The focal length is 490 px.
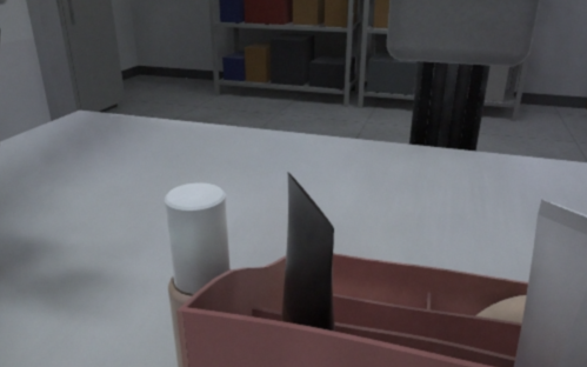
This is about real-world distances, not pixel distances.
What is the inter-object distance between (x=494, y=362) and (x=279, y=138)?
0.47 meters

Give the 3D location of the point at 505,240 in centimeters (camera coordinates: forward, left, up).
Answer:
(40.3, -17.2, -4.6)

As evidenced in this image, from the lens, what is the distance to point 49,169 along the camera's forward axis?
534mm

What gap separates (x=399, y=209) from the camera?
1.482ft

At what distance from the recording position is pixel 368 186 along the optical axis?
49.8cm

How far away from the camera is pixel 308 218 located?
151 millimetres

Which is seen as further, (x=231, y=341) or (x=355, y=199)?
(x=355, y=199)

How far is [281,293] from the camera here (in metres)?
0.27

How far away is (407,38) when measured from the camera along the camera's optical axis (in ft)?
1.99

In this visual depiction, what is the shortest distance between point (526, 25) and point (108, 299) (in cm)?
52.2

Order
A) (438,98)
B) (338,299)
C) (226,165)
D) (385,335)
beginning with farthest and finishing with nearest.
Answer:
(438,98)
(226,165)
(338,299)
(385,335)

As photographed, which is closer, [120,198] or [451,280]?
[451,280]

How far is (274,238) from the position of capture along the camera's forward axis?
0.41 m

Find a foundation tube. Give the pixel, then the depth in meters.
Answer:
[306, 238], 0.152 meters

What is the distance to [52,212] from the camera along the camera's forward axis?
1.460ft

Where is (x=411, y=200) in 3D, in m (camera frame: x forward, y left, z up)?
(0.469, -0.112, -0.016)

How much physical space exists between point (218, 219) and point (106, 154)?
424 millimetres

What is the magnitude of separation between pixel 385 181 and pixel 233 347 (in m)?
0.38
